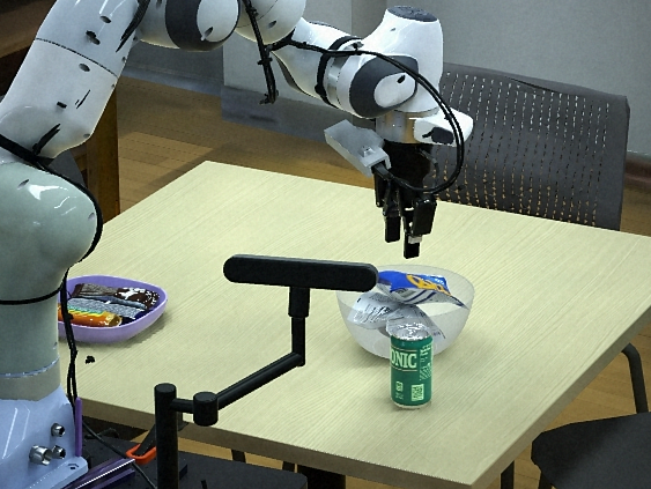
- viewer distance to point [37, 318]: 9.9 ft.
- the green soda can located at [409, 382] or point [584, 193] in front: The green soda can located at [409, 382].
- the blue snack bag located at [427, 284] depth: 11.8 ft.
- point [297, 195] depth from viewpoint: 13.9 ft.
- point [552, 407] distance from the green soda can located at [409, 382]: 0.7 ft.
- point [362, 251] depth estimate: 13.1 ft.
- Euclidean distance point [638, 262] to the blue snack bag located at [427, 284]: 1.6 ft.
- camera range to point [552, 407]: 11.4 ft.
